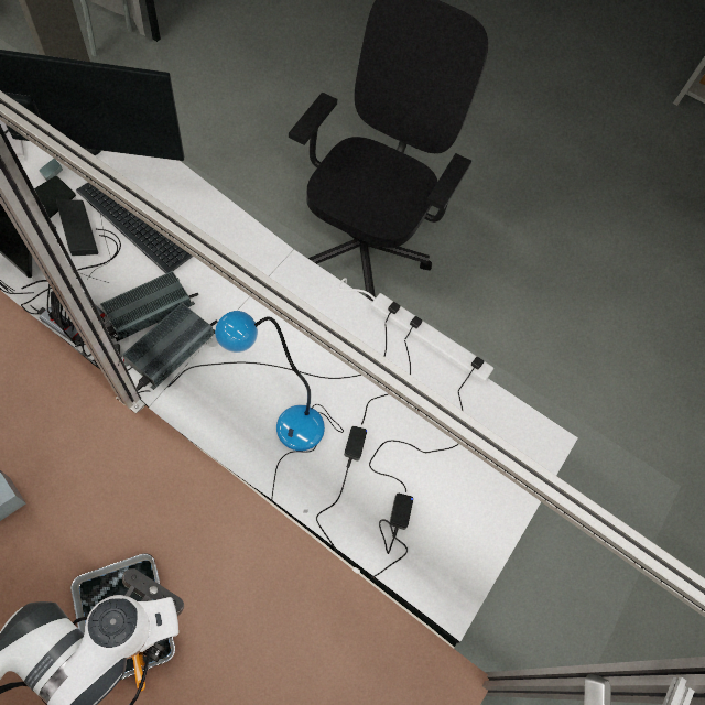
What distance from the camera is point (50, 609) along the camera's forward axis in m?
0.991

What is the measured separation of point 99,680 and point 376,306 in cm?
134.0

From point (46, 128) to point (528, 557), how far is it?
2257 mm

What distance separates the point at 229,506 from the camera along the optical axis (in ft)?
5.740

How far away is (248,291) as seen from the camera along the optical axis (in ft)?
2.386

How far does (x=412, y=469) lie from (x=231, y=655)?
0.671 metres

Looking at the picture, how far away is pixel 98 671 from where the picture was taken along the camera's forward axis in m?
0.951

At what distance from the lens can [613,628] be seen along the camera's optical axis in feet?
7.878

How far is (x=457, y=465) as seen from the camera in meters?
1.871

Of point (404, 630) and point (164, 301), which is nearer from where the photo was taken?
point (404, 630)

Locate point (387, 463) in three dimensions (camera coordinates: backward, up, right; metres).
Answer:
(-1.853, -0.315, 0.099)

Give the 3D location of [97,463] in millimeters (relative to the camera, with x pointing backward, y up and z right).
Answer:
(-1768, -301, -693)

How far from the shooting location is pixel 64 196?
2145 millimetres

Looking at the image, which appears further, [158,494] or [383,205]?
[383,205]

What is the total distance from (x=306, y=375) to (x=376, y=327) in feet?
0.904

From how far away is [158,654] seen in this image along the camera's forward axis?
3.886ft

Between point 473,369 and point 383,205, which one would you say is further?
point 383,205
